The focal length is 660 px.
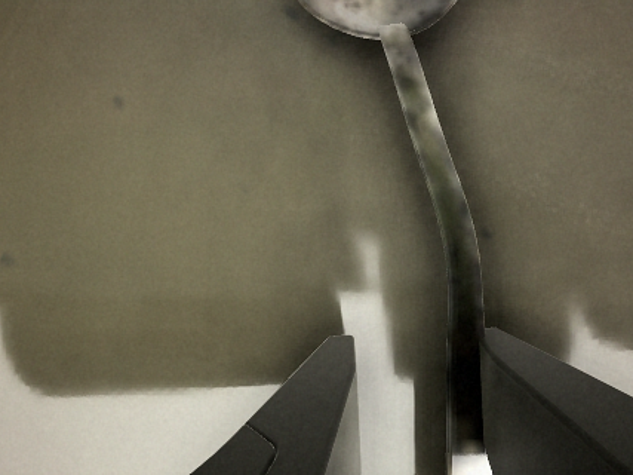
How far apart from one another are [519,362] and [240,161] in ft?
0.188

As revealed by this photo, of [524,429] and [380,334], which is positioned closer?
[524,429]

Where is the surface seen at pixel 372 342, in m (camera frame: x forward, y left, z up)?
(0.112, -0.010, -0.018)

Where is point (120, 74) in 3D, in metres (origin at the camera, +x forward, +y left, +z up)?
(0.117, 0.034, 0.028)

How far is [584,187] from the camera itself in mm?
112

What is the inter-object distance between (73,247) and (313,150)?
45 millimetres

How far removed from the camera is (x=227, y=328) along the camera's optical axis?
11.3cm

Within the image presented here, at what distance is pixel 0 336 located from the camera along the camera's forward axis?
115mm

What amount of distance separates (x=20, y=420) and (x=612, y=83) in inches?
4.61

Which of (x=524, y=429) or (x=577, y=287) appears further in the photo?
(x=577, y=287)

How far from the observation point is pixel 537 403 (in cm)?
7.7

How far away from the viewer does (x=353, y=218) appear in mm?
113

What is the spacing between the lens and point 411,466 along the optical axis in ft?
0.363

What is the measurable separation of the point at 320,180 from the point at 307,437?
2.13 inches

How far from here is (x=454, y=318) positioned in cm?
9.9

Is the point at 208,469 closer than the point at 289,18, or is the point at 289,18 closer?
the point at 208,469

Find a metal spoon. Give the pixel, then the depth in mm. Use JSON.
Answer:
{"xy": [402, 52], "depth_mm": 102}

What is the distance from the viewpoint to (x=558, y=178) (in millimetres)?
112
